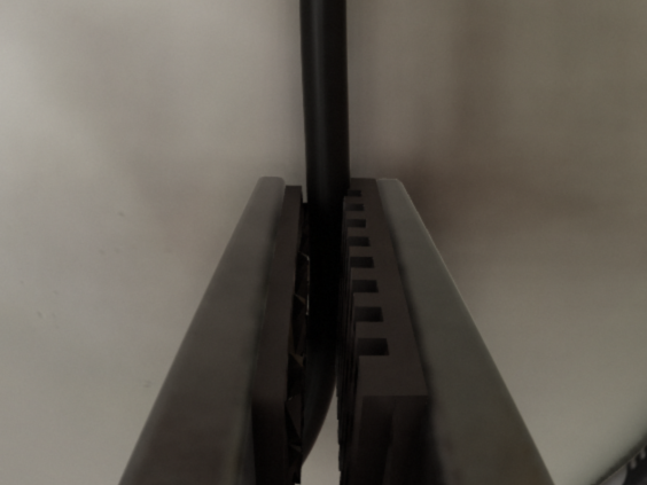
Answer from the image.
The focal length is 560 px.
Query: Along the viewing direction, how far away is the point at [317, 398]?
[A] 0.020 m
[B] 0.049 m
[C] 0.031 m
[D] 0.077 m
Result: D
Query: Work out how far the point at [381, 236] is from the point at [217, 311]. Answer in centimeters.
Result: 1.9 cm
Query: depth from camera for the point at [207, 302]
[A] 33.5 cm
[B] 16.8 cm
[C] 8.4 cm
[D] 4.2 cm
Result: D
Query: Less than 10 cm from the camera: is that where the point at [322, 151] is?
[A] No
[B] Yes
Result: B
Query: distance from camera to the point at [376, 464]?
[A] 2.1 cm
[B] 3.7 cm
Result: B
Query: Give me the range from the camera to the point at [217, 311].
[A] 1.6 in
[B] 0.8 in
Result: A
